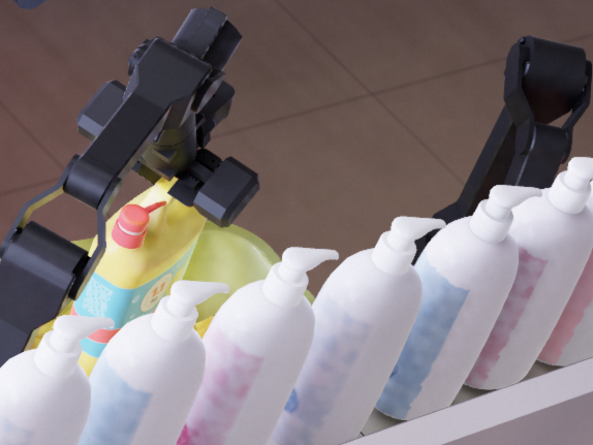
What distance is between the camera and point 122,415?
3598mm

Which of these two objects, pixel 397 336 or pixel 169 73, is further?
pixel 169 73

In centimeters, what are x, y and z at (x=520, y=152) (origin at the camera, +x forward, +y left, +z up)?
(457.6, -23.1, 7.2)

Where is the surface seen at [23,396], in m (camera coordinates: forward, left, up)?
(3.488, 0.216, -0.138)

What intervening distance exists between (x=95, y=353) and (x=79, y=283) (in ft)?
1.44

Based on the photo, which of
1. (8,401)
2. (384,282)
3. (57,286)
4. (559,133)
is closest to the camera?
(8,401)

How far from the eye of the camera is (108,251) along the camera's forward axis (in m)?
4.38

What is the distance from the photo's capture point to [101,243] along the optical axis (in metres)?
4.04

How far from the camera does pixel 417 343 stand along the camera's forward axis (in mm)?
3892

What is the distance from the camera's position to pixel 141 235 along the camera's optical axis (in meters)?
4.37

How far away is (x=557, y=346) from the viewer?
4.08 metres

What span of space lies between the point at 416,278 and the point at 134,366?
12.62 inches

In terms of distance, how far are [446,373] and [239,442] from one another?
264 mm

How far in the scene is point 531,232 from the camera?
12.891ft

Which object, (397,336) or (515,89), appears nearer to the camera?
(397,336)

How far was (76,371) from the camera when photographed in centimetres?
351.2

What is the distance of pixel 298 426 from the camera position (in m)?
3.83

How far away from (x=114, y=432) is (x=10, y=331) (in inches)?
19.06

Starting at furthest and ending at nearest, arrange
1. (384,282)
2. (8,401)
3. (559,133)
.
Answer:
(559,133) → (384,282) → (8,401)

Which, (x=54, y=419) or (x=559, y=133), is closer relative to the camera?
(x=54, y=419)

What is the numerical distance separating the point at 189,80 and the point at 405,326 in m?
0.48

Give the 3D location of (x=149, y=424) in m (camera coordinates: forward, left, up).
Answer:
(3.607, 0.120, -0.165)

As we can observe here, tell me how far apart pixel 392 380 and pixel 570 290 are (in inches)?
7.56
